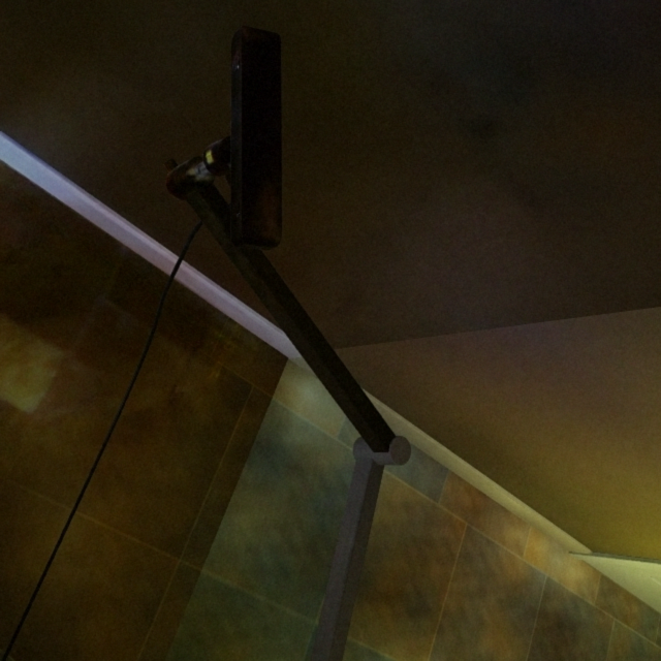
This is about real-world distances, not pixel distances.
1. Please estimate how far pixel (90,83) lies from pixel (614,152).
90 cm.
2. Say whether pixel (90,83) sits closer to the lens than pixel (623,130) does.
No.
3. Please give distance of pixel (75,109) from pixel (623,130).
99 cm.
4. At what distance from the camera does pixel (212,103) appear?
137 cm.
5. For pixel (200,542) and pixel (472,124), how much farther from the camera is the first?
83 cm.
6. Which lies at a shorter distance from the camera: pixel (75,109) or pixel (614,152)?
Pixel (614,152).
